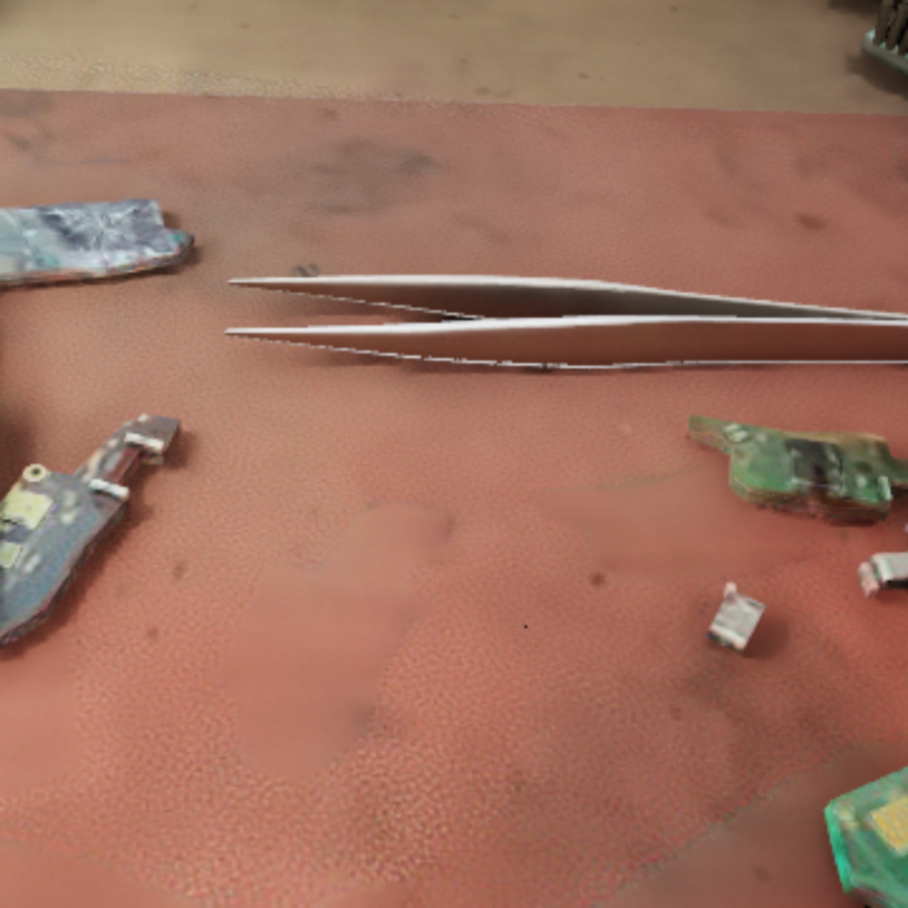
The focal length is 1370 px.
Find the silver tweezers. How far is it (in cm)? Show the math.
Location: (629, 311)
Opposite edges: (624, 365), (628, 285)
Size in pixels = sqrt((628 - 624)**2 + (365 - 285)**2) = 80 px
Physical size ~ 1.2 cm
Distance from the camera = focal length * physical size / size in pixels = 1370 * 1.2 / 80 = 20.6 cm
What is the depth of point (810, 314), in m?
0.204
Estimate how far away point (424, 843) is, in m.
0.155
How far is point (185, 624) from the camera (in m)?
0.174
